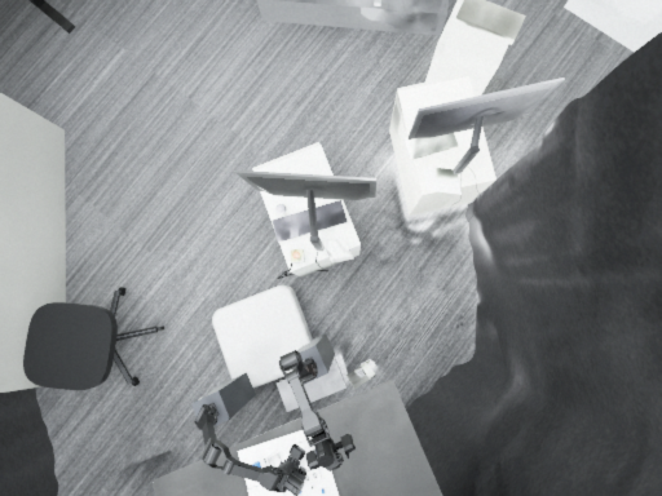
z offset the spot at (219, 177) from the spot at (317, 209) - 0.62 meters.
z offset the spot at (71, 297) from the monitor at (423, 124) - 0.89 meters.
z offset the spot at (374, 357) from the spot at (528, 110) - 0.63 meters.
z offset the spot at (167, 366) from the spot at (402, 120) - 0.40 meters.
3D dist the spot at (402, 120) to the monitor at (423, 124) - 0.43 meters.
